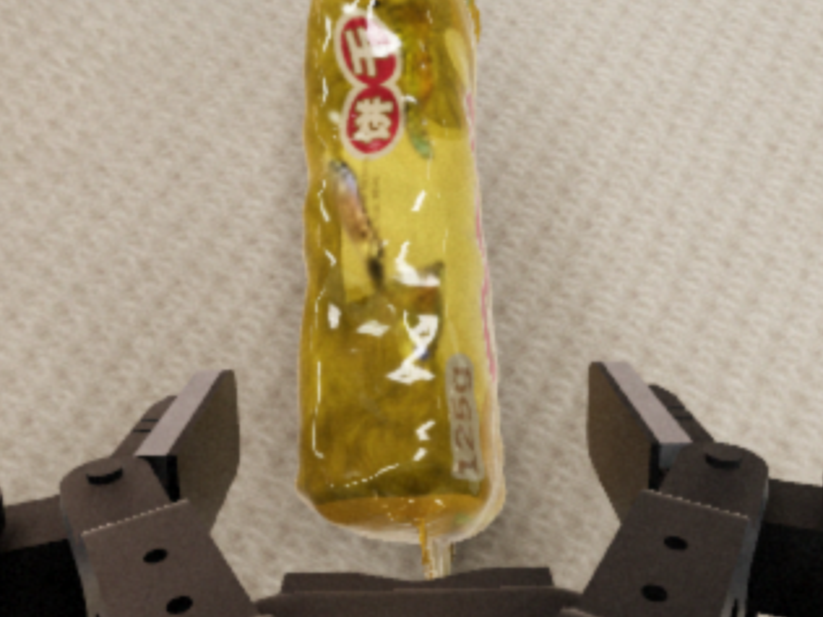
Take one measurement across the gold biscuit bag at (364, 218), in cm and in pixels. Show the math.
Actual size ≈ 4.6 cm
Opposite edges: (302, 218), (481, 218)
Apparent size = 481 − 302 = 179 px
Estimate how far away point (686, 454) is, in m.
0.11
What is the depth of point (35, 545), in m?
0.10
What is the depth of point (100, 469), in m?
0.10
